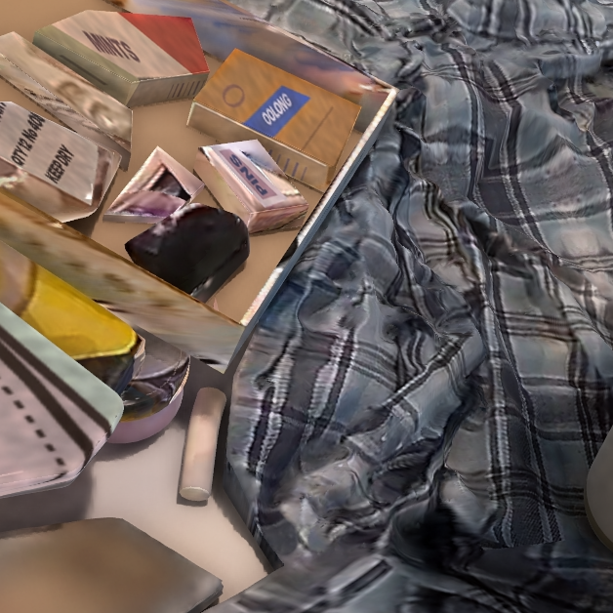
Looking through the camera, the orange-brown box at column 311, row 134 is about 66 cm away.
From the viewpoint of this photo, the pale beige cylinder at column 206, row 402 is 61 cm away.
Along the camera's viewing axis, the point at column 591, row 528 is 61 cm out.
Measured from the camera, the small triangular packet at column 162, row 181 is 64 cm away.
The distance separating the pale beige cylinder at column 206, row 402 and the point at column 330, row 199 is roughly 12 cm.
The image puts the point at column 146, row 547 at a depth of 56 cm.
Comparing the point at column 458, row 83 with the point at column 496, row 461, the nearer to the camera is the point at column 496, row 461.
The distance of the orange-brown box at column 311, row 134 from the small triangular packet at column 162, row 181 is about 8 cm.
